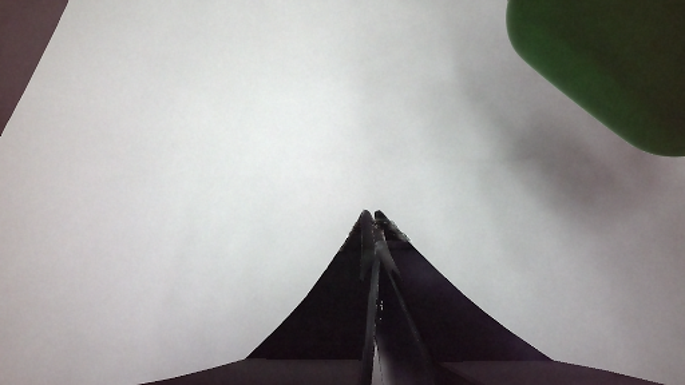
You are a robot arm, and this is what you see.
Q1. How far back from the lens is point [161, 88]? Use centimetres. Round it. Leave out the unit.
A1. 21

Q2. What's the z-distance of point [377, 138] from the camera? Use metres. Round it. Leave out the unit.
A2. 0.20

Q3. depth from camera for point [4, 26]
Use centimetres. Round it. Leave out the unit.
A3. 64

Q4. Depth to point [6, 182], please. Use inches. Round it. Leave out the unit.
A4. 7

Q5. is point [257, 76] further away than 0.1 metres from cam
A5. Yep

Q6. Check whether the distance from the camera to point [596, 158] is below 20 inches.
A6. Yep

